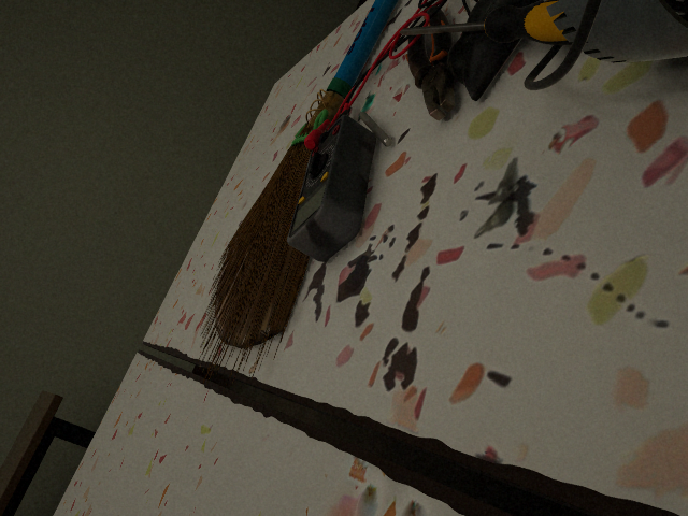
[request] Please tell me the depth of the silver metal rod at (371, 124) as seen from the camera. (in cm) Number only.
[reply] 61.7
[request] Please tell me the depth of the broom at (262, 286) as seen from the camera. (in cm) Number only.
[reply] 65.0
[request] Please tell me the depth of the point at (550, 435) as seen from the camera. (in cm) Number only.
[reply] 25.8
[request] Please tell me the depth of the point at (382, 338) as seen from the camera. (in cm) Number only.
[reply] 41.4
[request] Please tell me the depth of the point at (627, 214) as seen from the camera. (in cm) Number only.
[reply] 28.1
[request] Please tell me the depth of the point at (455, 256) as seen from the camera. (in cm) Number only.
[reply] 38.6
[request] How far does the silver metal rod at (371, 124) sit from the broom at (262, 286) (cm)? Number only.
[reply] 19.6
